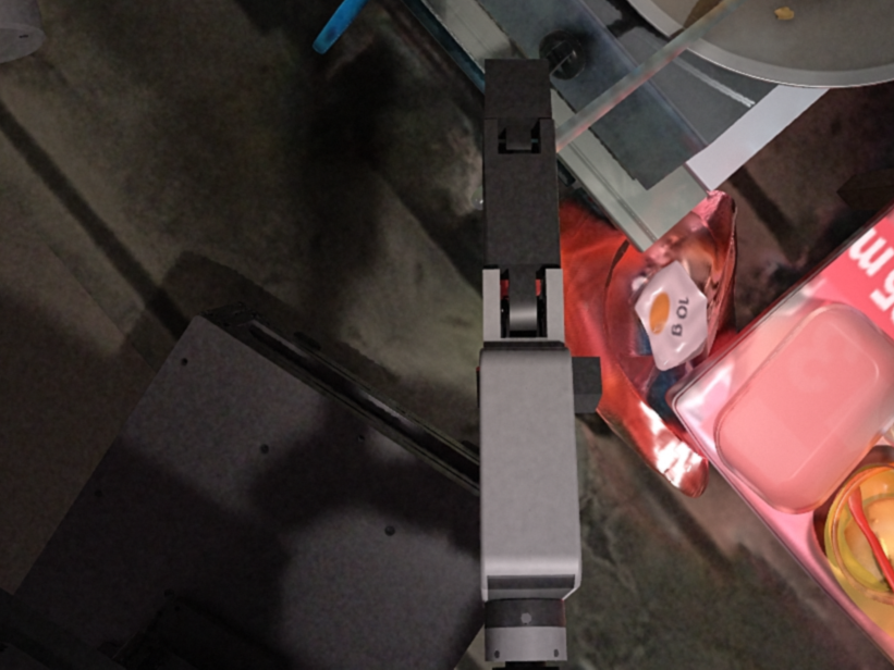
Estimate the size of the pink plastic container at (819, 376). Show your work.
Actual size ≈ 19.0 cm
Edge pixels: (746, 486), (882, 330)
Size in the image = √((882 − 746)² + (486 − 330)²) = 207 px
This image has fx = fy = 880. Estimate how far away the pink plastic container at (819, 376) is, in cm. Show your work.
Distance = focal length × actual size ÷ size in the image = 880 × 19.0 ÷ 207 = 80.8 cm
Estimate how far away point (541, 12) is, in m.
0.77
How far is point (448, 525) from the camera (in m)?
1.09
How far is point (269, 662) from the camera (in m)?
1.08
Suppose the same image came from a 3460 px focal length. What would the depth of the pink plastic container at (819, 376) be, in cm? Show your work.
Distance = focal length × actual size ÷ size in the image = 3460 × 19.0 ÷ 207 = 317.6 cm
